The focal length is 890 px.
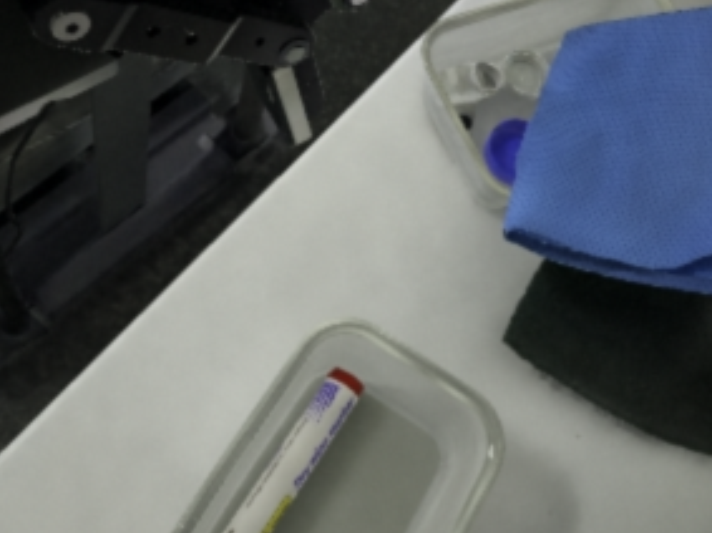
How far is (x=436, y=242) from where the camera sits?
50.3 cm

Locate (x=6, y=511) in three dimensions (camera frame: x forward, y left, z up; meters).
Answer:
(0.418, 0.157, -0.110)

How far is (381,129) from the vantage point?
51.7cm

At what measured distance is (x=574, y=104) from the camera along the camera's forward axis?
0.499 meters

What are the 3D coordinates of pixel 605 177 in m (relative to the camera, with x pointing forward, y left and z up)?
(0.459, -0.133, 0.048)

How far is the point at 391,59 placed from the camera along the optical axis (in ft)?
5.199

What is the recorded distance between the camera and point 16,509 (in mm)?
419

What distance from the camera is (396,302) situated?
19.18 inches

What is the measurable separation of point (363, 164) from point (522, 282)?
4.49 inches

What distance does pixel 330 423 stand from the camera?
0.440m

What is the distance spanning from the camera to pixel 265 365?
0.462 m
